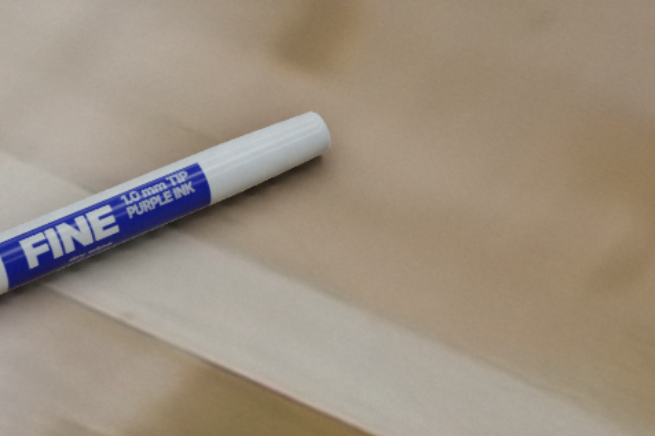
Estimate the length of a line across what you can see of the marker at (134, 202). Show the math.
Real size ≈ 1.1 cm
Edge pixels: (125, 181), (147, 232)
Size in the image = √((147 − 125)² + (232 − 181)²) = 56 px
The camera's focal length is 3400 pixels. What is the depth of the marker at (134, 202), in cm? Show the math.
Depth = focal length × real size ÷ size in the image = 3400 × 1.1 ÷ 56 = 66.8 cm
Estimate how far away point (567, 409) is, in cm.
68.2
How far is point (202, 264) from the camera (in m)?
0.699
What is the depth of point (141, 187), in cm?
69.6
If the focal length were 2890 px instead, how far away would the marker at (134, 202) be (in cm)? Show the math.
Depth = focal length × real size ÷ size in the image = 2890 × 1.1 ÷ 56 = 56.8 cm
